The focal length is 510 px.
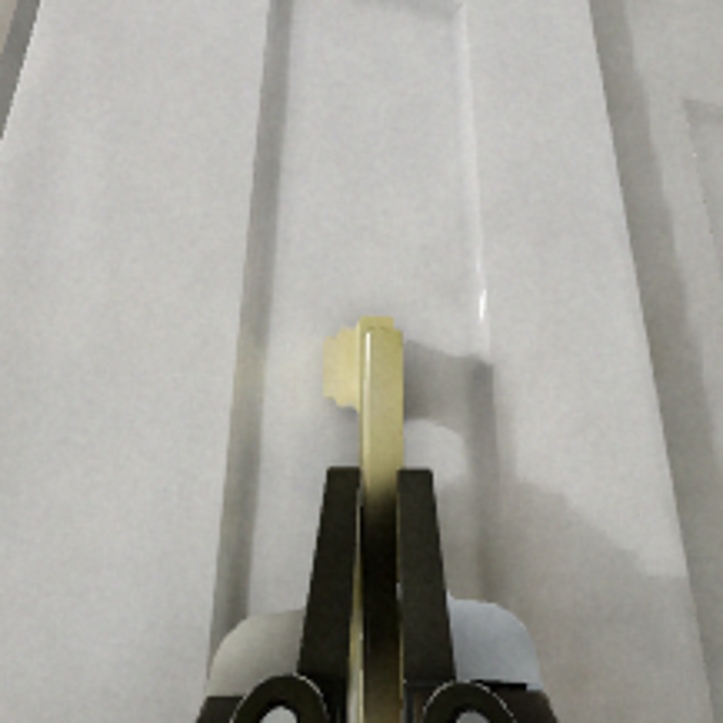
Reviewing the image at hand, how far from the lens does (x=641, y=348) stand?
0.160 metres

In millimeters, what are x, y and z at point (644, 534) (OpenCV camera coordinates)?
(78, 37, 159)

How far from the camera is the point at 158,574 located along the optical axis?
0.124 m

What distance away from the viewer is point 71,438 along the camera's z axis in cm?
11.8

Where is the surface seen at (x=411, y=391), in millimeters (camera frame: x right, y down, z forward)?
(14, 0, 144)

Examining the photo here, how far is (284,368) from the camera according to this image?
13.4cm

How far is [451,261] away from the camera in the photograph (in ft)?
0.481

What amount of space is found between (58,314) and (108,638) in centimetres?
6.1

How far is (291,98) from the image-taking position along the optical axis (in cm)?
13.2

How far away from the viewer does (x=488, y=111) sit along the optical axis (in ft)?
0.477

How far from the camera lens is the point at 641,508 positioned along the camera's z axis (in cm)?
15.9

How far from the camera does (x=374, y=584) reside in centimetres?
11.4

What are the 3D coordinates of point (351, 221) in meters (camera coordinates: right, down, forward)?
(-0.002, -0.045, 0.138)
